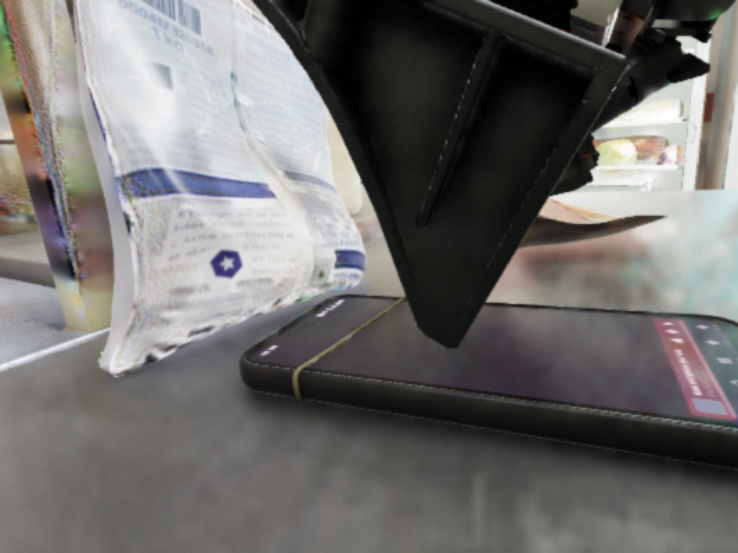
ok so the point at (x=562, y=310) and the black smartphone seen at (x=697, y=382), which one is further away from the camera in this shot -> From the camera's viewpoint, the farther of the point at (x=562, y=310) and the black smartphone seen at (x=697, y=382) is the point at (x=562, y=310).
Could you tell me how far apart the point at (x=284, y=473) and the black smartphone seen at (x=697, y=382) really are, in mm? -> As the crow flies, the point at (x=284, y=473) to the black smartphone seen at (x=697, y=382) is 114 millimetres.
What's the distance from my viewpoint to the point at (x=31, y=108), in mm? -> The distance between the lens and the point at (x=31, y=108) is 202 millimetres.
